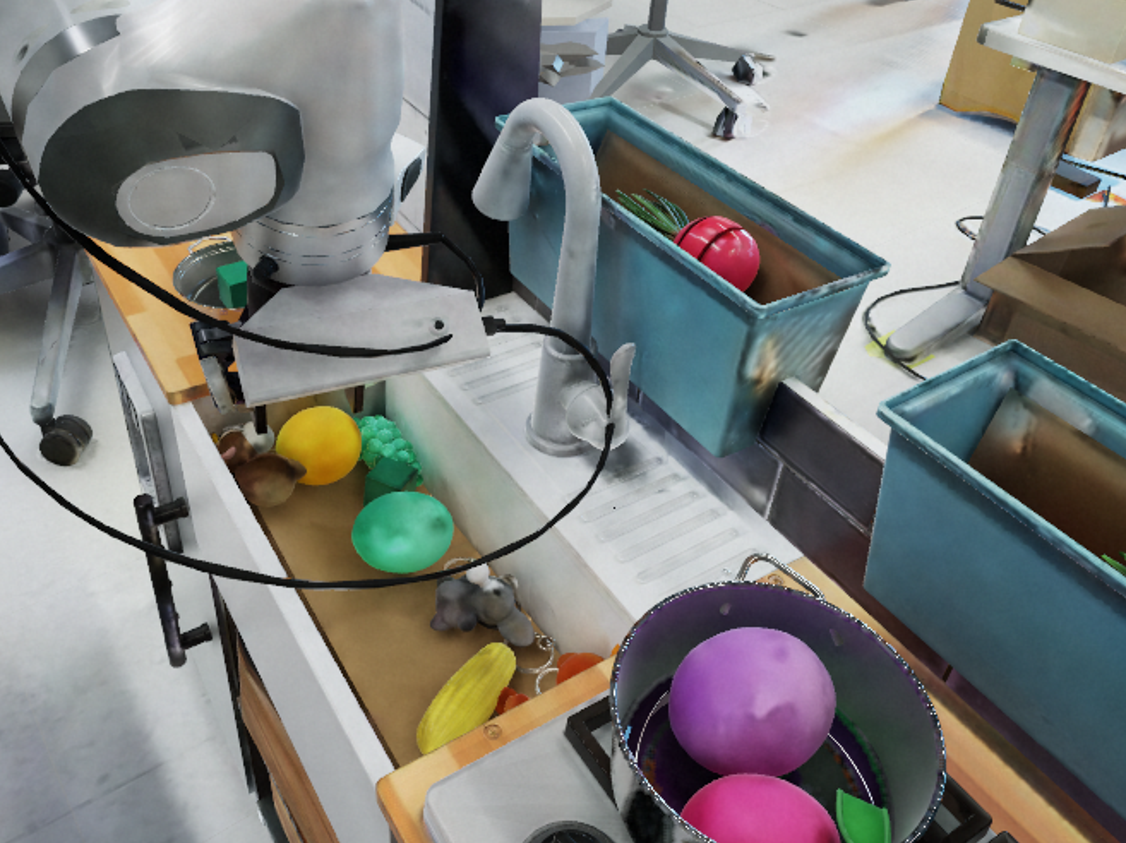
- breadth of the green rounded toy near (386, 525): 66 millimetres.
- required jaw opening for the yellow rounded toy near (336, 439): 50 millimetres.
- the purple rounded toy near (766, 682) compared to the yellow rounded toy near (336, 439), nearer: The purple rounded toy.
